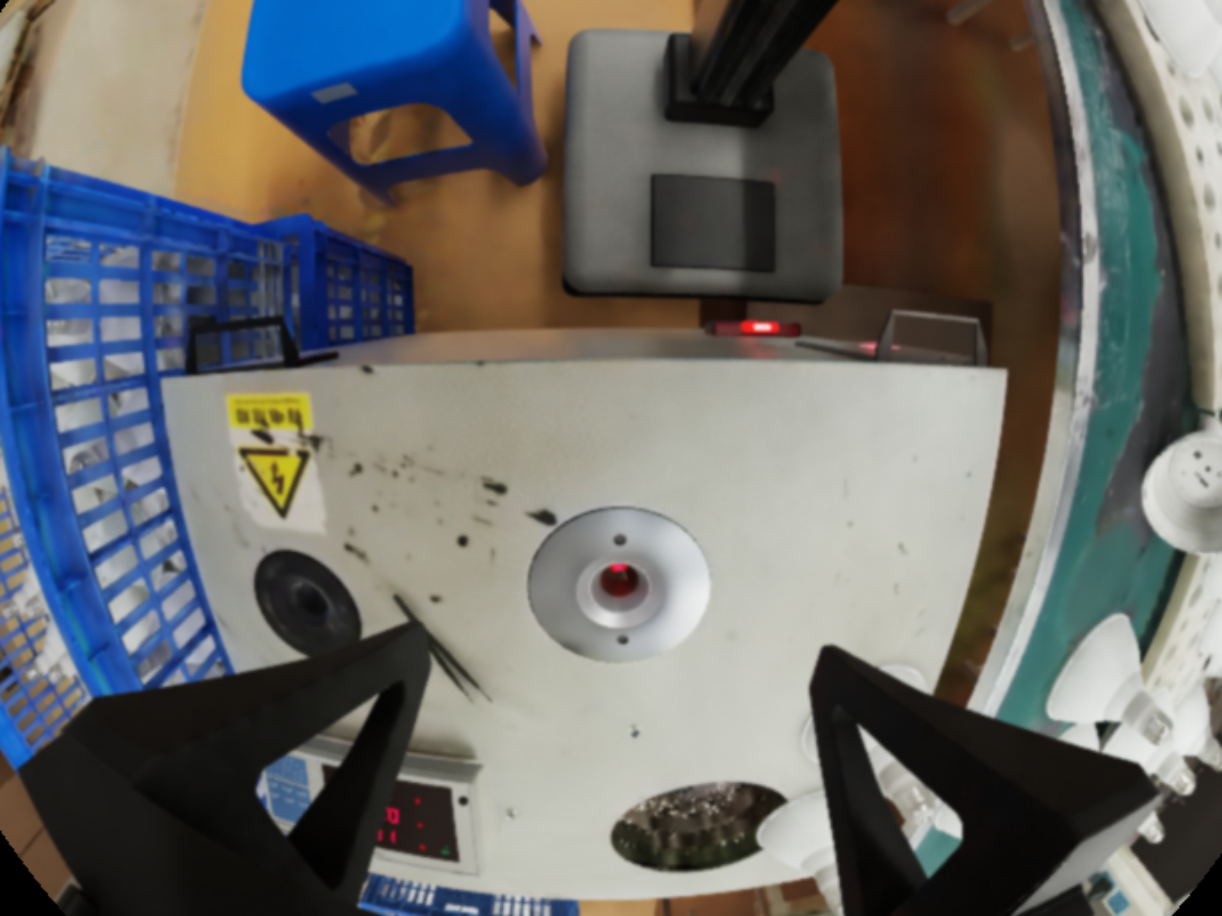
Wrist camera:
### Edge to edge, how wide is the round metal socket at (643, 623) in inches?
4.7

### Guess how far the round metal socket at (643, 623) is from the lens. In inches, please.
12.8

